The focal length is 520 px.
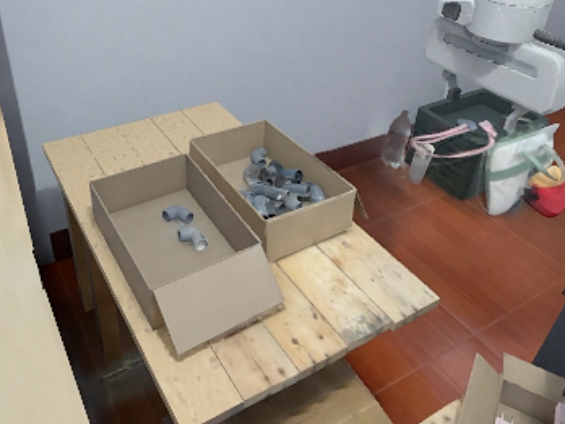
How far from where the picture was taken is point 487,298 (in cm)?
176.5

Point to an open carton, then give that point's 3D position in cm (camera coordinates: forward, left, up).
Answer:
(137, 241), at (97.0, 27.5, -5.4)

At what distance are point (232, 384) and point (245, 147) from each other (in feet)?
1.86

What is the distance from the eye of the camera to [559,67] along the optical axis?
0.64 meters

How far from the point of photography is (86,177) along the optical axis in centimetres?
110.2

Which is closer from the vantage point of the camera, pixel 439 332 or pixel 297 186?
pixel 297 186

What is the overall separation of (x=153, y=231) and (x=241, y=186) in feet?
0.75

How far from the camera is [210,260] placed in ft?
3.13

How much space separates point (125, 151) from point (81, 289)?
1.603 feet

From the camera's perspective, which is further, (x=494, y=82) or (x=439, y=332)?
(x=439, y=332)

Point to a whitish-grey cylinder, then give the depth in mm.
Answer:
[422, 156], 2122 mm

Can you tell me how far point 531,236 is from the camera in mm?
2029

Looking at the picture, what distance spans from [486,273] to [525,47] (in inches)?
51.41

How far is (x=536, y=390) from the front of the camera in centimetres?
78.4

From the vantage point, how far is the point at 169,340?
82.3 cm

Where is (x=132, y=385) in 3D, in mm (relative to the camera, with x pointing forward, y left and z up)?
(1366, 389, -439)

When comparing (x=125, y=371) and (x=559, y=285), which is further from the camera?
(x=559, y=285)

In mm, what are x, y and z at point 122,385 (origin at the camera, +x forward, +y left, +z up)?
(1362, 413, -439)

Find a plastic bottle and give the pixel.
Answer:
[398,135]

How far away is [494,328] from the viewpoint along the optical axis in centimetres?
167.2
